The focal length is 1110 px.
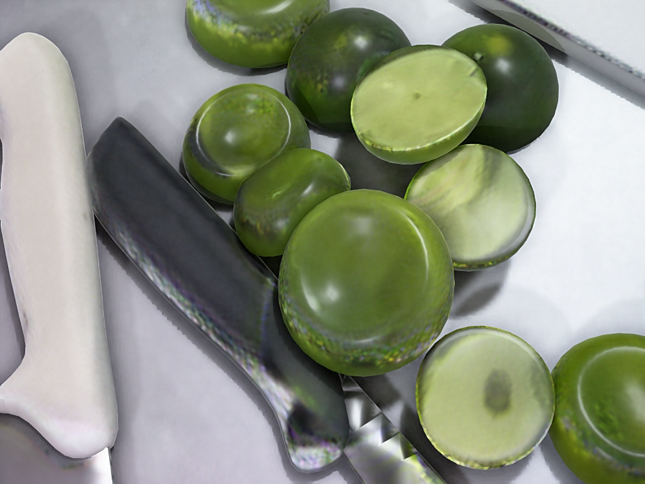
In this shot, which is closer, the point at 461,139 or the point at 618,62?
the point at 461,139

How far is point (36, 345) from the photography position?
331 mm

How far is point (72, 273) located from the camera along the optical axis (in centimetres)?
33.8

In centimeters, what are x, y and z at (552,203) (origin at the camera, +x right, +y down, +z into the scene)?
(7.5, -1.3, 36.1)

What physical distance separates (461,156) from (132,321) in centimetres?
11.6

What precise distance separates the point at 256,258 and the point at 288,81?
66 millimetres

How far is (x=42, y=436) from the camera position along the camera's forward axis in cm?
33.0

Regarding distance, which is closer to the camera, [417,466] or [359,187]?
[417,466]

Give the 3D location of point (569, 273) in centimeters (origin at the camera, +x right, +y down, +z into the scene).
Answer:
(7.9, 1.0, 35.2)

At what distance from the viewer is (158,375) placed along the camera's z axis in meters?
0.34

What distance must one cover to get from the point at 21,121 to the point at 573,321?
0.611 feet

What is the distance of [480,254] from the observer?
330 mm

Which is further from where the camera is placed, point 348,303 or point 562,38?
point 562,38

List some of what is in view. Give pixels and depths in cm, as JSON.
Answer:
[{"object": "green lime", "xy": [366, 300], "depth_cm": 32.1}, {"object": "knife", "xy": [140, 213], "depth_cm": 34.9}]

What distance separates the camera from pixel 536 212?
360mm

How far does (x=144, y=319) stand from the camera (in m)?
0.35

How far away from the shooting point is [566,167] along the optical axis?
365 millimetres

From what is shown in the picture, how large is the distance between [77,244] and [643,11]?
0.20 meters
